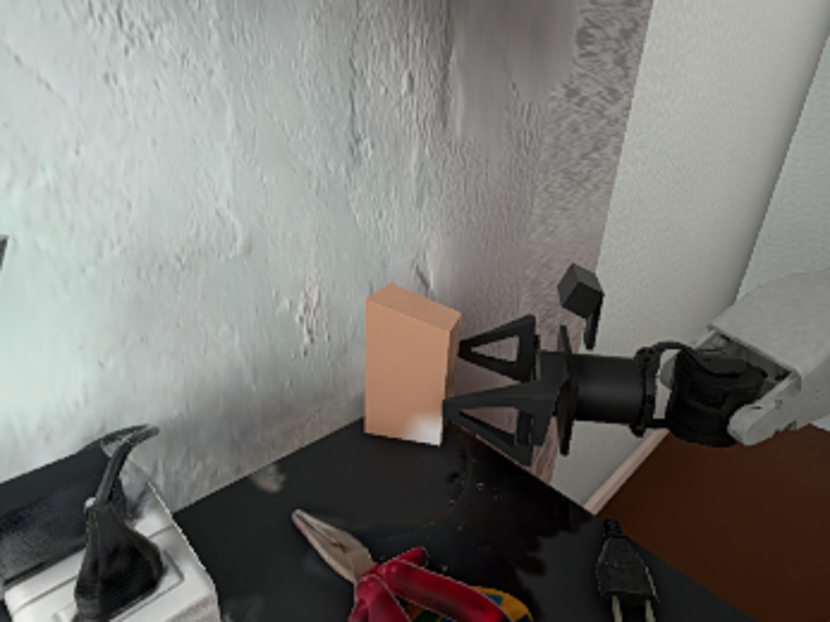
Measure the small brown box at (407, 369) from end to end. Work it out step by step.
Actual span ≈ 12.2 cm
Opposite edges: (401, 438), (415, 294)
Span in the image = √((415 - 401)² + (438 - 294)²) = 145 px
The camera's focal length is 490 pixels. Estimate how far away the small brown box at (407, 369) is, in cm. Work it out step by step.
Depth = focal length · actual span / span in the image = 490 · 12.2 / 145 = 41.2 cm
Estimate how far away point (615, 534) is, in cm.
32.9
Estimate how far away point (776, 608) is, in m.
1.127
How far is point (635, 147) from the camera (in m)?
0.779
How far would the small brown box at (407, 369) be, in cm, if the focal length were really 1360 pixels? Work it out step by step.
Depth = focal length · actual span / span in the image = 1360 · 12.2 / 145 = 114.4 cm
